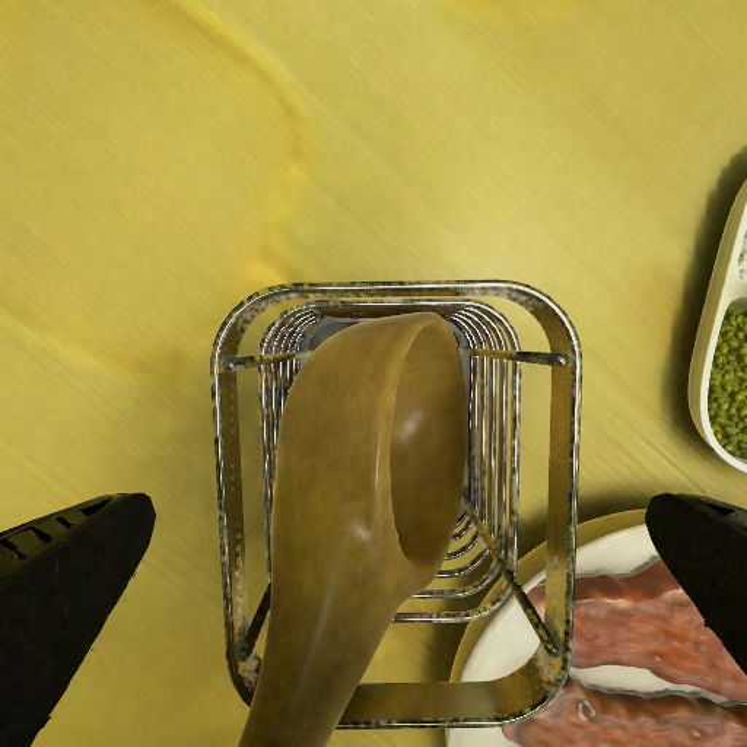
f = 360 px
Estimate the left/right move needed to align the gripper with the brown wooden spoon seen at (404, 490).
0.3 inches to the right
Would moving the gripper 1 inch in its pointing direction leave it still before the point at (267, 471)? (Y/N)
N
Quick check: the point at (584, 19) or the white divided dish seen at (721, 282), which is closer to the claw?
the white divided dish
Tell me the sideways distance I'd have to cover to line up with the point at (737, 24).
6.4 inches to the right
